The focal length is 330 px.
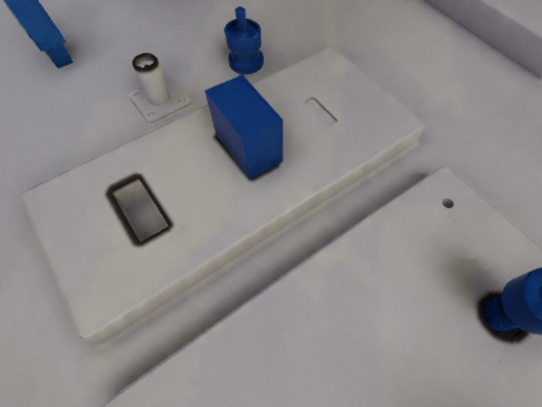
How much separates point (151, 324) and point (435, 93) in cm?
12.8

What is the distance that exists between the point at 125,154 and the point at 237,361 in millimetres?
70

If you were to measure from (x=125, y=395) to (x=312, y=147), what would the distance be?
0.265ft

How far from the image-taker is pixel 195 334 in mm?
85

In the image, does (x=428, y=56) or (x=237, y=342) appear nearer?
(x=237, y=342)

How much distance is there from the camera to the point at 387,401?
0.067m

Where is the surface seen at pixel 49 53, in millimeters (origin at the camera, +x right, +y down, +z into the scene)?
(-83, -56, 134)

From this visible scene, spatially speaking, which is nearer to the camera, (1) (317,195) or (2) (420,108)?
(1) (317,195)

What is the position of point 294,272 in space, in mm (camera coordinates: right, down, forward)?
(7, 18, 83)

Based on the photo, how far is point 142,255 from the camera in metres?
0.088

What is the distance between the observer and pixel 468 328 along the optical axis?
0.243 feet

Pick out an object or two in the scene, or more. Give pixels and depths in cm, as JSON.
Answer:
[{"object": "small blue bolt", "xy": [541, 314], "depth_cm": 5.7}, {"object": "small blue connector", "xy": [243, 58], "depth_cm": 13.0}]

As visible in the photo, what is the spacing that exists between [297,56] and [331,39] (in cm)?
1.9

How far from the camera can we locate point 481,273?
80 millimetres

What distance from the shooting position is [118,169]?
10.3 centimetres

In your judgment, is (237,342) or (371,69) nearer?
(237,342)

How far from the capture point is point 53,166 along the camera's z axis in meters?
0.115

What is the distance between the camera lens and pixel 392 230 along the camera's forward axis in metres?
0.088
